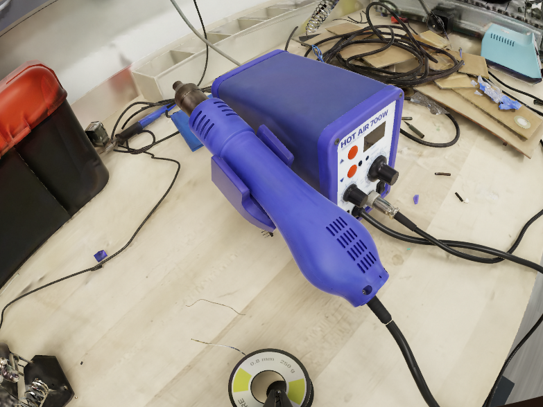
<question>Estimate the camera's range to the blue hot air gun at <352, 264>. In centimeters, please.</question>
<answer>around 17.9 cm</answer>
<question>Depth estimate for the solder wire spool at <250, 378>, please. In centimeters, please.</question>
<answer>around 18.0 cm</answer>
<question>Between the spot at pixel <250, 309> and the light blue soldering station at <505, 42>, which is nearer the lens?</question>
<answer>the spot at pixel <250, 309></answer>
<question>Is the blue soldering iron at <138, 124> less than 70 cm from the camera?</question>
<answer>yes</answer>
<question>Where along the depth axis is the spot at pixel <245, 68>, counting from the camera (centimeters)?</question>
<answer>around 28.3 cm</answer>
